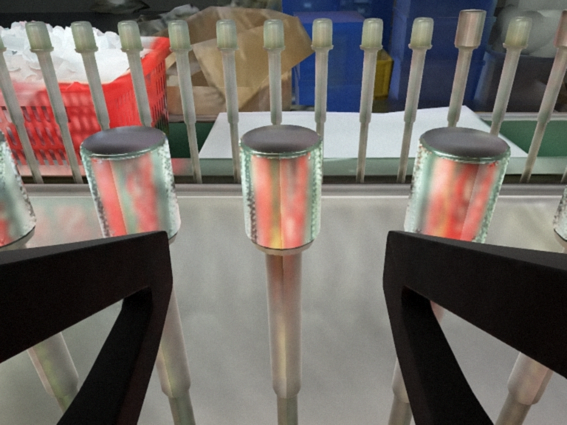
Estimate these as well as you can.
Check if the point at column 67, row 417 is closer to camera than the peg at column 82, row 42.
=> yep
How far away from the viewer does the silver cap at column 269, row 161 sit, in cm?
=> Approximately 11.9 cm.
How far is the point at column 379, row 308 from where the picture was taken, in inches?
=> About 14.1 in from the camera.
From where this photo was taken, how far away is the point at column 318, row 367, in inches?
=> The point at column 318, row 367 sits about 12.1 in away.
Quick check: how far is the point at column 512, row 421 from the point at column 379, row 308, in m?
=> Roughly 0.171 m in a straight line.
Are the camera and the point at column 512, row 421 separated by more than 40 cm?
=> nope
